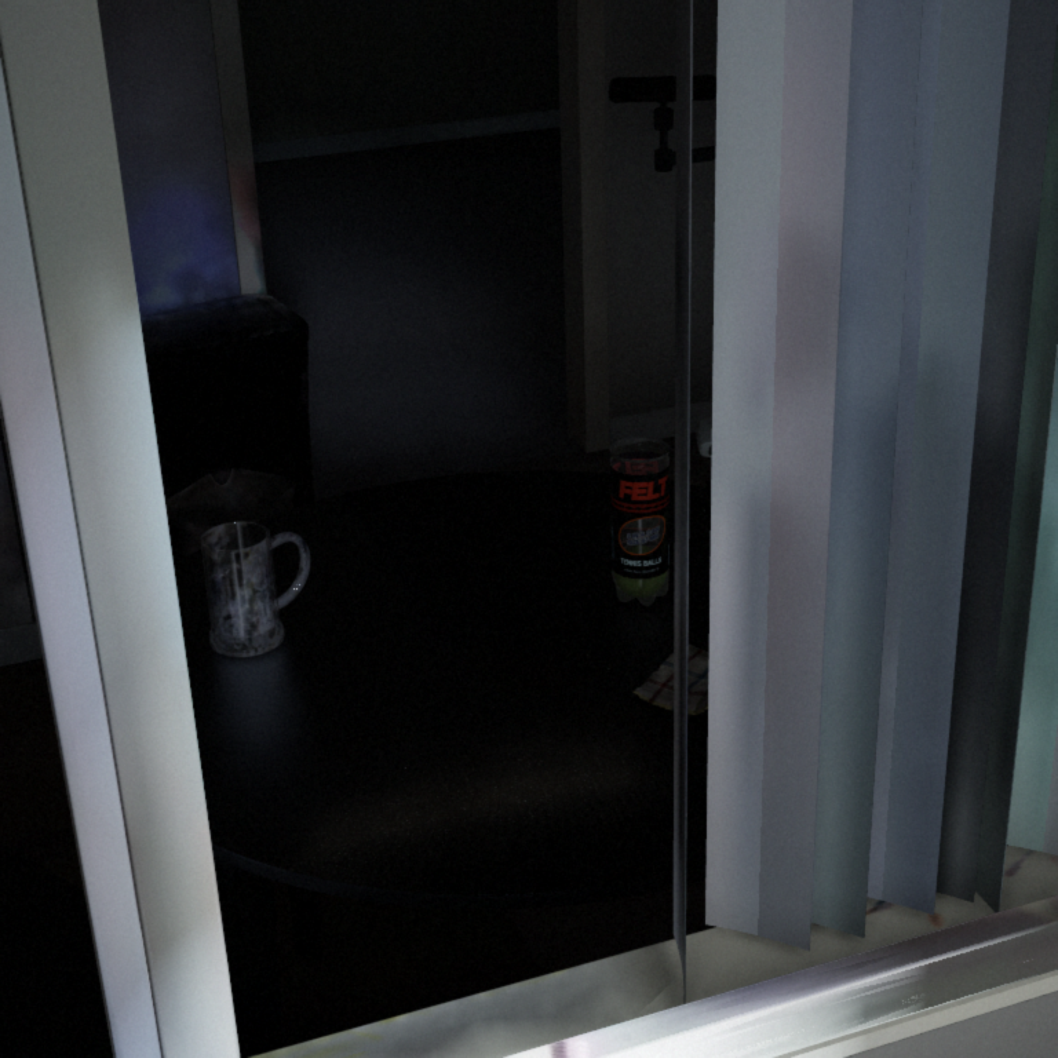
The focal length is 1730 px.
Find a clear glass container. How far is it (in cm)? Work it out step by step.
Location: (247, 621)
Endpoints: (255, 522), (255, 655)
Span in the image = 655 - 522 = 133 px
Real span ≈ 16.7 cm
Distance = focal length · real span / span in the image = 1730 · 16.7 / 133 = 217.2 cm
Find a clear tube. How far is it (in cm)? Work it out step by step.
Location: (648, 529)
Endpoints: (639, 437), (639, 602)
Span in the image = 602 - 437 = 165 px
Real span ≈ 21.4 cm
Distance = focal length · real span / span in the image = 1730 · 21.4 / 165 = 224.4 cm
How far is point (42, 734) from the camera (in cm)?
346.9
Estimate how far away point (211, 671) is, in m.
2.147
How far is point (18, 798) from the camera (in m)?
3.268
